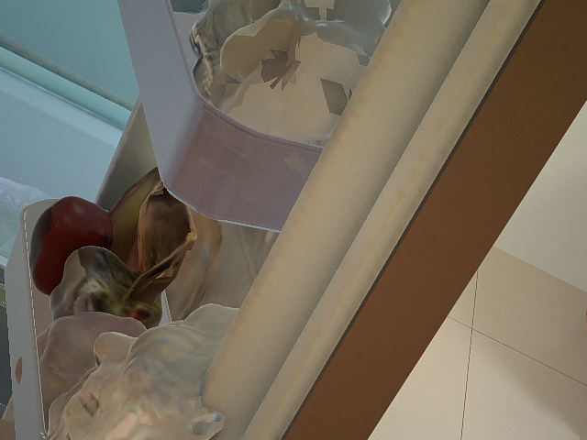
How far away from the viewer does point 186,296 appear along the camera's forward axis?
3.881 ft

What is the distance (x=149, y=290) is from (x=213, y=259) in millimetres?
79

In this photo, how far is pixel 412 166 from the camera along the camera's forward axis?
0.780 m

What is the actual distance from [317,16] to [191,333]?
0.942ft

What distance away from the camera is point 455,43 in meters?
0.766

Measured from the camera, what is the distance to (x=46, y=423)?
1.084 metres

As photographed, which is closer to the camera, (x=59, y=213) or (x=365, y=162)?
(x=365, y=162)

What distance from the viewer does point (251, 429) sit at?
36.24 inches

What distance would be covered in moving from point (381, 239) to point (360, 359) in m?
0.108

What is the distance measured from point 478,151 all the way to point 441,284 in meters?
0.114

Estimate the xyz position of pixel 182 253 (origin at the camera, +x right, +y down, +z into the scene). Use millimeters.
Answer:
(-106, 32, 1138)

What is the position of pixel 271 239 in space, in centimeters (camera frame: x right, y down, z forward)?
(-1.9, 1.7, 102.8)

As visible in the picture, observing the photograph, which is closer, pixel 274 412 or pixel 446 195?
pixel 446 195

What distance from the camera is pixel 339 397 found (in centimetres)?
89.0

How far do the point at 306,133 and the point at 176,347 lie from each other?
0.231 meters

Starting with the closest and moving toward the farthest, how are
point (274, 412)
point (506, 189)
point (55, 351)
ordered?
point (506, 189) < point (274, 412) < point (55, 351)

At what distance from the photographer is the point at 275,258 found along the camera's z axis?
86.3 centimetres

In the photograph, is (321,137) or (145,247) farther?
(145,247)

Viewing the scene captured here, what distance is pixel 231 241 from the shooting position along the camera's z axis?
1.107 metres

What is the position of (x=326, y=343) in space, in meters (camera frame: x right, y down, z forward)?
(0.024, 0.089, 0.860)

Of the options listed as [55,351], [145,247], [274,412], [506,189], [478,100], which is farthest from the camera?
[145,247]

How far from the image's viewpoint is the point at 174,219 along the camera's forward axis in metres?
1.170

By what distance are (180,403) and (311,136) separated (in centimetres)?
24.7
